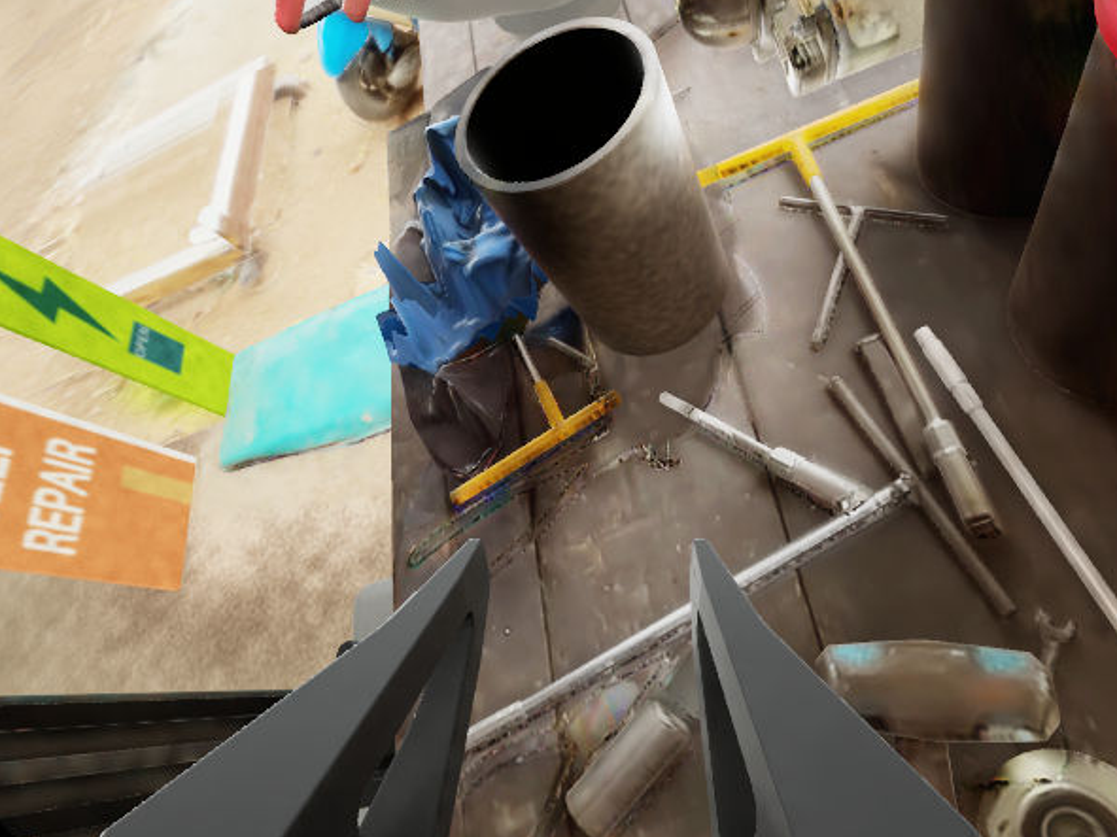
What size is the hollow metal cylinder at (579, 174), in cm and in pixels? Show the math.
Physical span ≈ 16.4 cm
Edges: (532, 36), (641, 356)
Span in pixels = √((641 - 532)² + (356 - 36)²) = 338 px
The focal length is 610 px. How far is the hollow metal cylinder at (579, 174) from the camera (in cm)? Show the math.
Depth = focal length × physical span / span in pixels = 610 × 16.4 / 338 = 29.6 cm
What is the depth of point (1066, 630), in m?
0.246
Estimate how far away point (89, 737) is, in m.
0.461
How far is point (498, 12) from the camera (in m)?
0.458
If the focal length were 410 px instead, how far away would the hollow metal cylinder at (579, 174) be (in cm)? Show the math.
Depth = focal length × physical span / span in pixels = 410 × 16.4 / 338 = 19.9 cm
